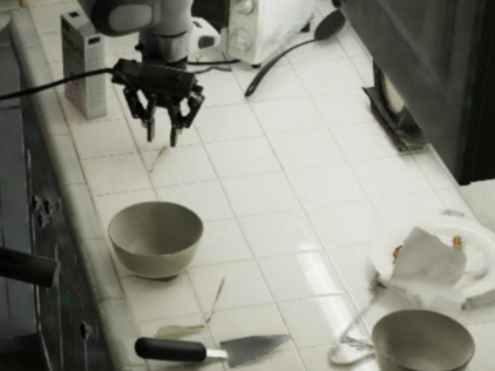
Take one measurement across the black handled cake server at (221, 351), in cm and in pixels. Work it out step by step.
Actual span ≈ 19.6 cm
Edges: (136, 353), (269, 351)
Apparent span = √((269 − 136)² + (353 − 351)²) = 133 px
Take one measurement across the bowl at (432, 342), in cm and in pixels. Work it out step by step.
Actual span ≈ 13.7 cm
Edges: (375, 351), (475, 351)
Apparent span = 475 − 375 = 100 px
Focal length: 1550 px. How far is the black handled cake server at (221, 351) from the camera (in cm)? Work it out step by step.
Depth = focal length × actual span / apparent span = 1550 × 19.6 / 133 = 228.4 cm
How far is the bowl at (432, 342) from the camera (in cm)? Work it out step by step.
Depth = focal length × actual span / apparent span = 1550 × 13.7 / 100 = 212.3 cm
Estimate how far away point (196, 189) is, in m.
2.54
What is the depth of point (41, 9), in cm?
304.2
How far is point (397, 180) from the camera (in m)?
2.55
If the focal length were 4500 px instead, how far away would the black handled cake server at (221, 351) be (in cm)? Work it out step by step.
Depth = focal length × actual span / apparent span = 4500 × 19.6 / 133 = 663.2 cm
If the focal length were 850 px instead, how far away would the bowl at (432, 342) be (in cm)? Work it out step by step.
Depth = focal length × actual span / apparent span = 850 × 13.7 / 100 = 116.5 cm
